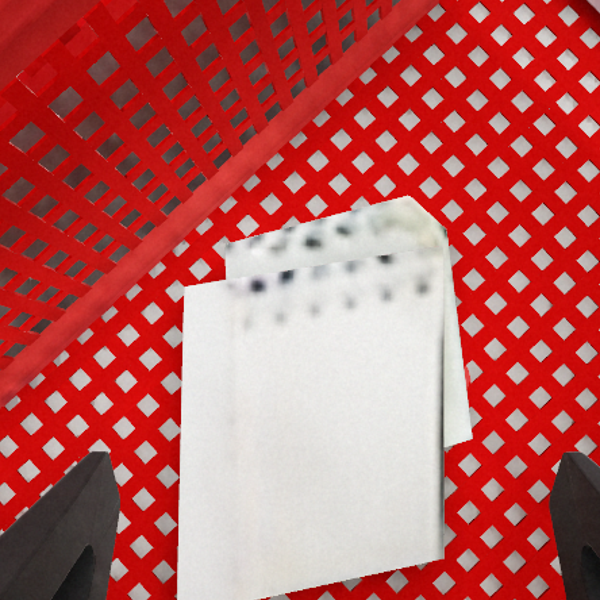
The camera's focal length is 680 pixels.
> Could you work out the distance between point column 143, row 207 and point column 92, row 93?
[A] 0.089 meters [B] 0.041 meters
B
> Point column 553, row 85: more than 0.41 meters from the lens or not?
[A] No [B] Yes
A
> distance from camera to the small notepad at column 285, row 399?
[A] 0.389 meters [B] 0.246 meters [C] 0.156 meters
C
